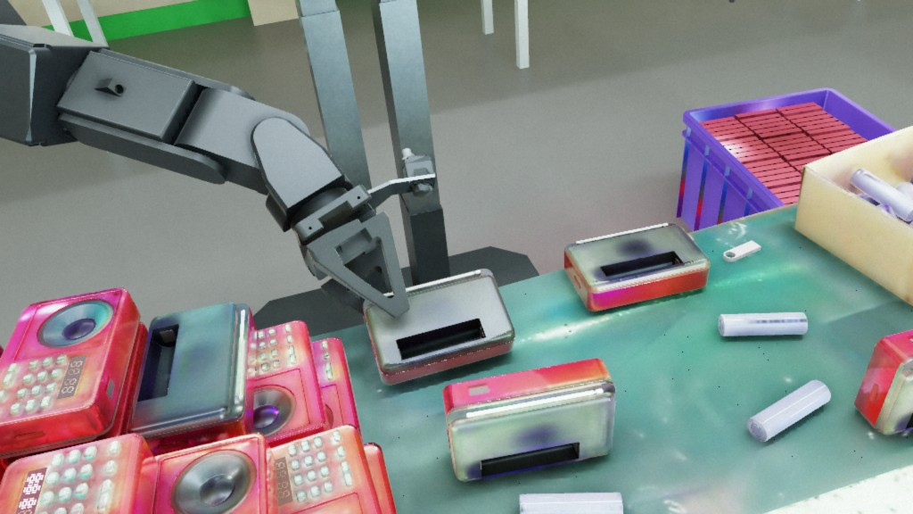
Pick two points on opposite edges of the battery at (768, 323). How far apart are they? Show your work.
Real span ~ 6.8 cm
Endpoints: (718, 325), (807, 323)
Apparent span = sqrt((807 - 718)**2 + (325 - 323)**2) = 89 px
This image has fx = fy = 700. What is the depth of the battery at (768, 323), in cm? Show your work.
Distance from the camera = focal length * real span / apparent span = 700 * 6.8 / 89 = 53.5 cm
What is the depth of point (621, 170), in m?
2.214
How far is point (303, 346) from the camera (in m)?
0.522
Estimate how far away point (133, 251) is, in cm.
208.9
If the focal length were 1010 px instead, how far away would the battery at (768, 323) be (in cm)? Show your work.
Distance from the camera = focal length * real span / apparent span = 1010 * 6.8 / 89 = 77.2 cm
